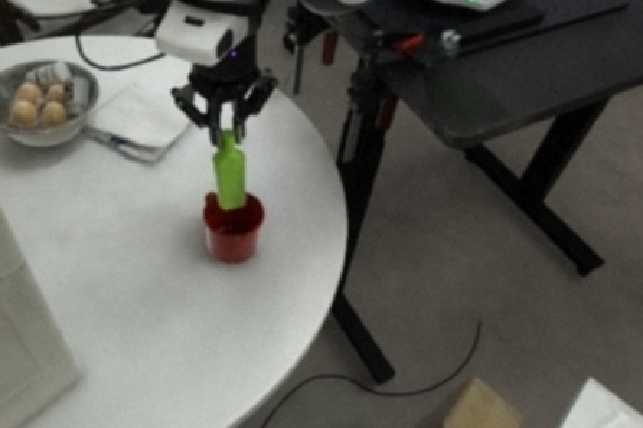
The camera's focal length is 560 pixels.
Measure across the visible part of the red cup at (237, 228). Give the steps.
Physical size ≈ 7.7 cm
Edges: (206, 228), (260, 228)
Size in pixels = 260 - 206 = 54 px
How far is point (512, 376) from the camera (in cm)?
156.0
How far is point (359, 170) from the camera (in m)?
1.167
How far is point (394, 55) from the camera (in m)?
0.866
